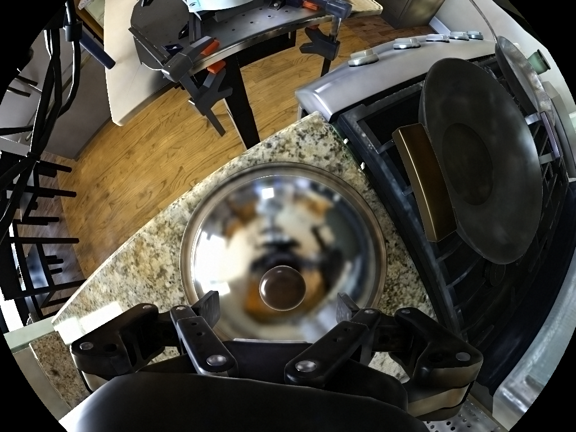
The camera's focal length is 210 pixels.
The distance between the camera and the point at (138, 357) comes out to 6.4 centimeters.
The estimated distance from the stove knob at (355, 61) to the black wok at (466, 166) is 22.4 centimeters.
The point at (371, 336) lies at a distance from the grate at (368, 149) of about 20.9 centimeters.
